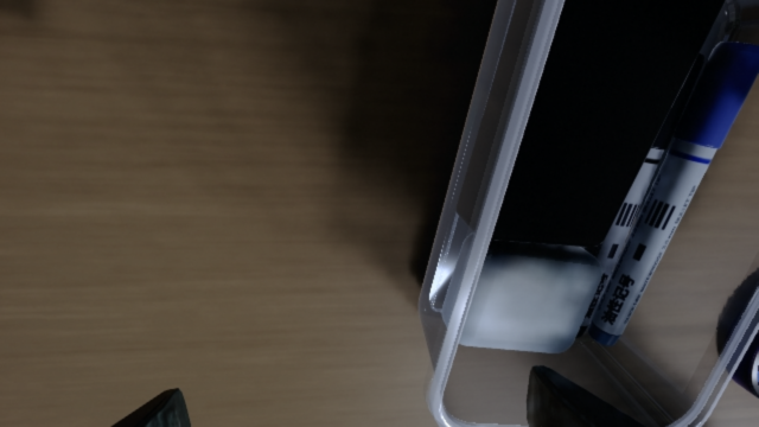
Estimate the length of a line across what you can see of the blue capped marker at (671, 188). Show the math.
True size: about 14.4 cm
Edges: (595, 341), (744, 42)
Apparent size = sqrt((744 - 595)^2 + (341 - 42)^2) = 334 px
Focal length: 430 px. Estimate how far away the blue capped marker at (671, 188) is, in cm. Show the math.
Distance from the camera = focal length * true size / apparent size = 430 * 14.4 / 334 = 18.5 cm
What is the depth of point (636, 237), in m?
0.200
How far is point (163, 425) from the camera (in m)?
0.081
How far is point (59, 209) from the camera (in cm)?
18.1
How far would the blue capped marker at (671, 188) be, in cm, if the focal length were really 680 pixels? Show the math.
Distance from the camera = focal length * true size / apparent size = 680 * 14.4 / 334 = 29.3 cm
